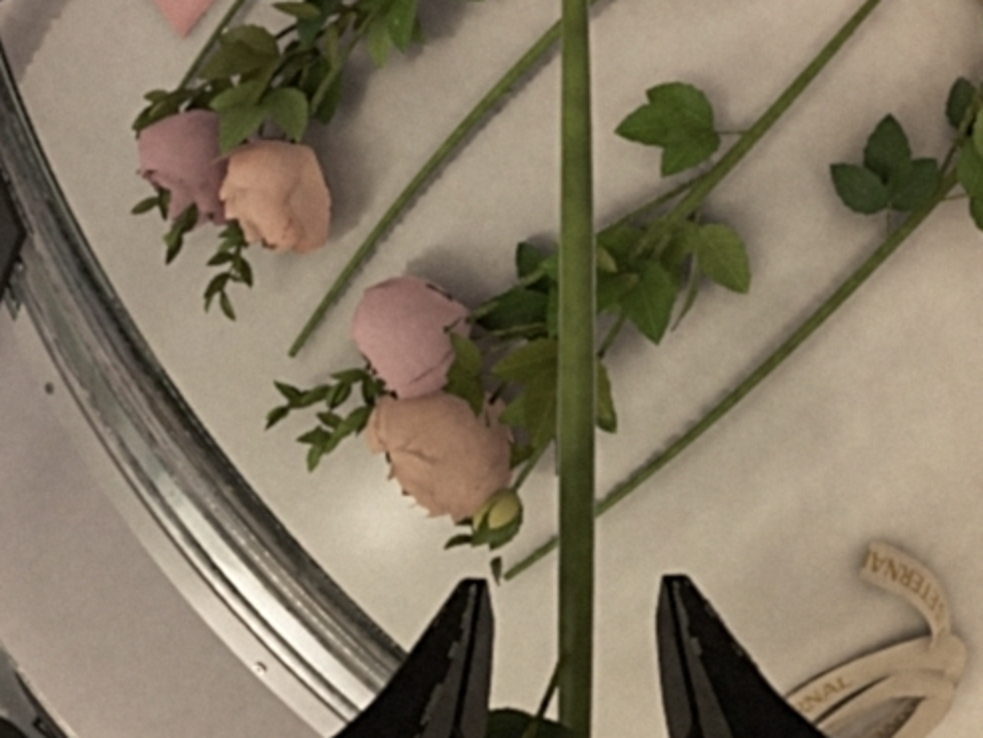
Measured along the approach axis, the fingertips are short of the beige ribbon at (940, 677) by 7.6 centimeters.
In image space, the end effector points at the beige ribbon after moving down.
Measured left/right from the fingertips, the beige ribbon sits 23.0 centimeters right.
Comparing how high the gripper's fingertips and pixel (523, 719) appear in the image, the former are higher.
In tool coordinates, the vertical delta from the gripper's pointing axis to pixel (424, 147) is 4.2 centimeters up.
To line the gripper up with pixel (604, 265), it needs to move 1.3 centimeters right.
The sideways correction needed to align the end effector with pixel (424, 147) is 7.1 centimeters left.
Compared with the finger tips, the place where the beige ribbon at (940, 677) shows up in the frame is lower.
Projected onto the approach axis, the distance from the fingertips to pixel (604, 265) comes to 14.5 centimeters.
